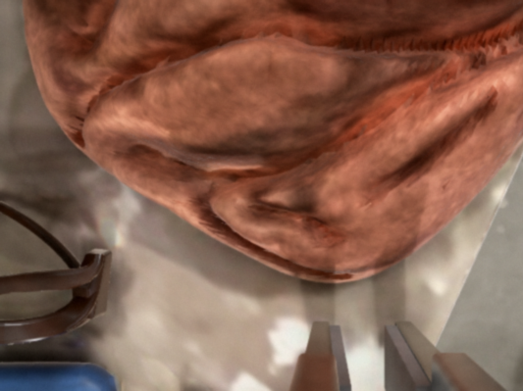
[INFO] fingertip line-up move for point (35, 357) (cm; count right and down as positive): -10.0, 0.7
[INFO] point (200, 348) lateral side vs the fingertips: left
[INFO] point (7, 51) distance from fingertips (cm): 14.1
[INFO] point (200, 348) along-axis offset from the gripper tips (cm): 1.5
